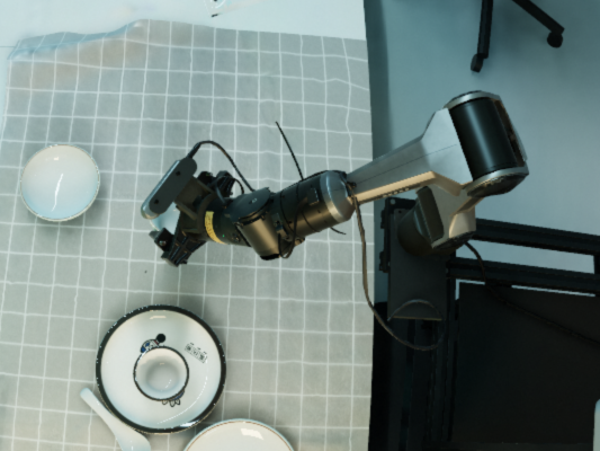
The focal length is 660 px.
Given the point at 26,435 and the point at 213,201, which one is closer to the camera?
the point at 213,201

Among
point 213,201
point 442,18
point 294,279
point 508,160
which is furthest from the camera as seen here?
point 442,18

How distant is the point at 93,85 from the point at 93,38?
0.085m

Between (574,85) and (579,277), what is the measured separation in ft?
4.155

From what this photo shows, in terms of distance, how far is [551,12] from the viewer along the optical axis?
2227 millimetres

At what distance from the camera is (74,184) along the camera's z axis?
984mm

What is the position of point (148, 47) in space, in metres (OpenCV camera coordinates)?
(-0.254, -0.307, 1.078)

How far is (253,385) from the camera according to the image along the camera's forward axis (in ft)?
3.113

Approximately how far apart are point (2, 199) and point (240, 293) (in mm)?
407

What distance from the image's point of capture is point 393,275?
1025 millimetres

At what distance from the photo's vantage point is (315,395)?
96.0 cm

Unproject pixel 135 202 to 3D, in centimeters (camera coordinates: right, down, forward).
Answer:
(-25.5, -3.6, 99.9)

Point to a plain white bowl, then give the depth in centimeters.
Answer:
[55, 169], 98.1 centimeters

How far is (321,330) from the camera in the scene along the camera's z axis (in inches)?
38.97

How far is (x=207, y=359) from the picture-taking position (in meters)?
0.940

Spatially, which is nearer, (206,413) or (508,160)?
(508,160)

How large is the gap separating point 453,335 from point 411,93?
1.114 meters

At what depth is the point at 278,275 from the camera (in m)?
1.004
